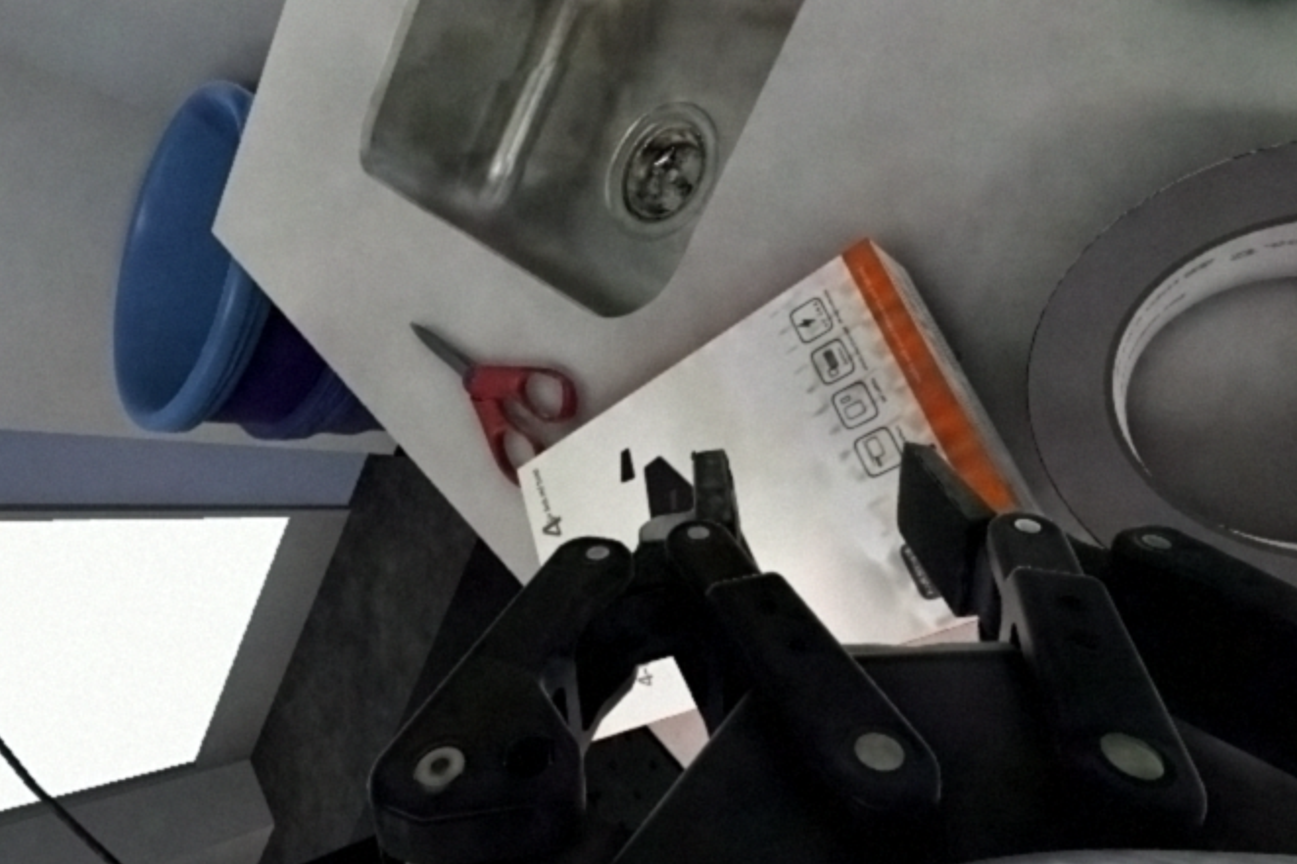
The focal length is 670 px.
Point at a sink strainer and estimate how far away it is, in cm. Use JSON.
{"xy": [678, 153], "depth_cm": 58.5}
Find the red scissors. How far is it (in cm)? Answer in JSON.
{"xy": [488, 398], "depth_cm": 40.4}
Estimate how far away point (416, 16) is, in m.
0.566
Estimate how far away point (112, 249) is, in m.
1.200
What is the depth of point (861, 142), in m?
0.285
